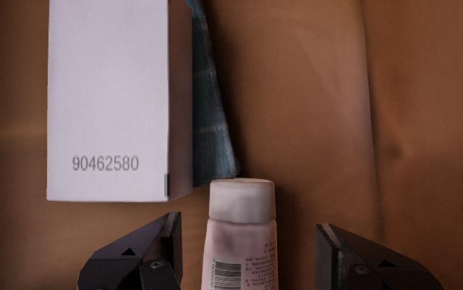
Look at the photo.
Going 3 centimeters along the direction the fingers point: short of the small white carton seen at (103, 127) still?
no

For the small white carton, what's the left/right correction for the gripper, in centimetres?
5.9 centimeters left to line up with the small white carton.

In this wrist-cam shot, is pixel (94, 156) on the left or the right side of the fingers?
I'm going with left.

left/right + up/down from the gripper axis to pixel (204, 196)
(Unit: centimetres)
Move 2.1 centimeters left and 0.4 centimeters up to align with pixel (204, 196).

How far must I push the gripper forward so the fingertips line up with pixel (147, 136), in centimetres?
About 1.1 centimeters.

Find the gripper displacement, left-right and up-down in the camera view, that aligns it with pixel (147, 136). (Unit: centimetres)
Shift 4.1 centimeters left and 4.3 centimeters up.

